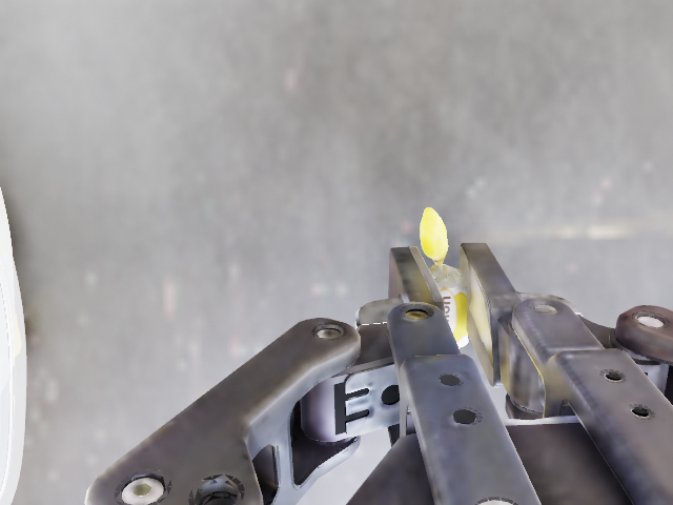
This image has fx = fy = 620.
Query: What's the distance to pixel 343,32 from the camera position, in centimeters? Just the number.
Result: 17.1
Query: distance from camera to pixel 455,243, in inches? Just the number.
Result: 7.6
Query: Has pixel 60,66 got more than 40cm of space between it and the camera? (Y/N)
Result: N
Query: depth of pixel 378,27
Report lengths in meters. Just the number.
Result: 0.170
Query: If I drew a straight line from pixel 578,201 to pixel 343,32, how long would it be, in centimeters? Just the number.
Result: 8.7
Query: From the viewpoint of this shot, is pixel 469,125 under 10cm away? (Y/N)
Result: N
